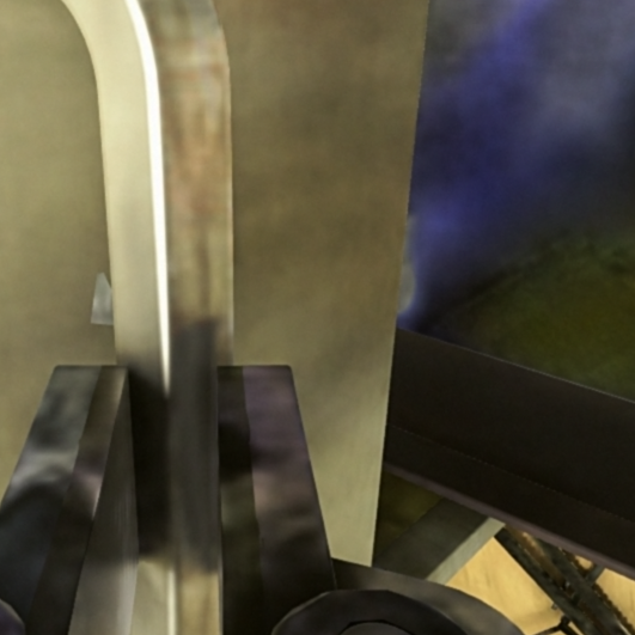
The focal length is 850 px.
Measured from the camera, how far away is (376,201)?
0.16 m

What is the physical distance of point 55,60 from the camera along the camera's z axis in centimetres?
9.2

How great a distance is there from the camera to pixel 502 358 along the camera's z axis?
37.6 centimetres

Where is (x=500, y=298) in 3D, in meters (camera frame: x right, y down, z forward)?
(0.075, -0.008, 0.366)

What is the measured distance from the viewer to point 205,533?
0.278 feet

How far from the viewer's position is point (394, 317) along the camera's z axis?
0.17m

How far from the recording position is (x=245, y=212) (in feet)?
0.42

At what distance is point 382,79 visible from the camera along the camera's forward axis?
0.482 feet

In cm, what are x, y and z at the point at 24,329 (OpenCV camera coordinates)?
(-3.5, 0.1, 9.8)

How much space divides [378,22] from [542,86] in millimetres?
206

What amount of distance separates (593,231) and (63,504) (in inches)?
12.02

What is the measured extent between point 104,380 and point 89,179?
0.04 meters

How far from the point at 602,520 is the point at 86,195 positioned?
0.962 feet

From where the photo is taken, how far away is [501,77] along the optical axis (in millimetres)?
338

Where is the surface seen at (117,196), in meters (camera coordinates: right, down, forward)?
(-0.017, -0.010, 0.070)

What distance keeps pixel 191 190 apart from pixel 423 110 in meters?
0.31

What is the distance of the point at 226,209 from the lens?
2.92 inches
